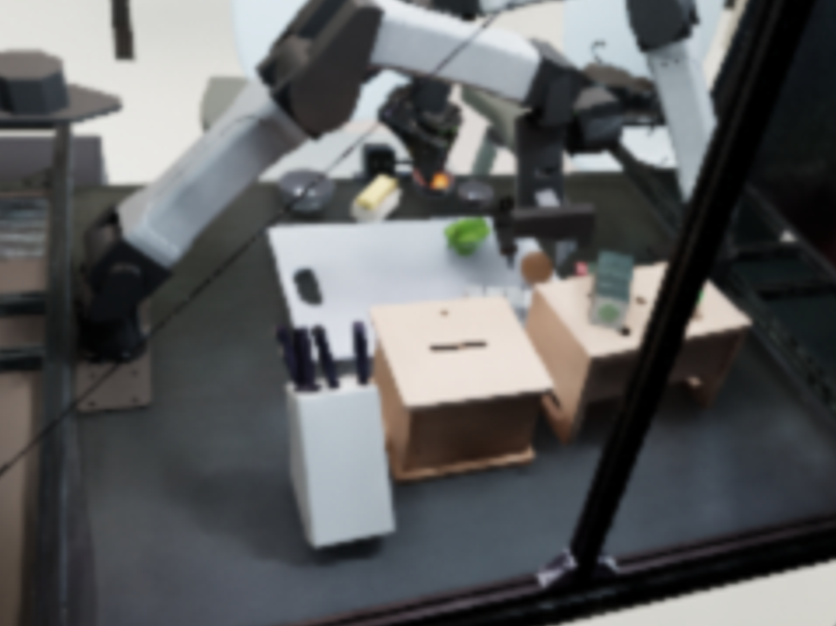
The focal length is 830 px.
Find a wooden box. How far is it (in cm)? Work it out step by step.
Location: (456, 365)
Opposite edges: (448, 301), (476, 471)
Span in the image = √((476 - 448)² + (471 - 301)²) = 172 px
Physical span ≈ 17.7 cm
Depth = focal length × physical span / span in the image = 830 × 17.7 / 172 = 85.4 cm
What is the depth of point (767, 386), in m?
1.023
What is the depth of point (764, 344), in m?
1.090
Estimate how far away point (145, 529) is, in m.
0.732
